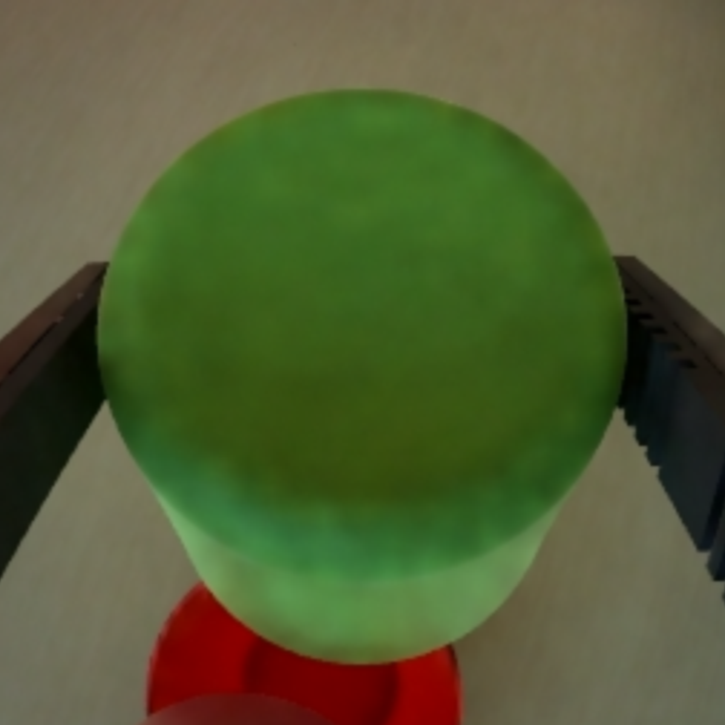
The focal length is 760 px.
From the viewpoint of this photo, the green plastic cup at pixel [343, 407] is 6.9 cm away.
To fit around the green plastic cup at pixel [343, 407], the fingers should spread 5.2 cm.
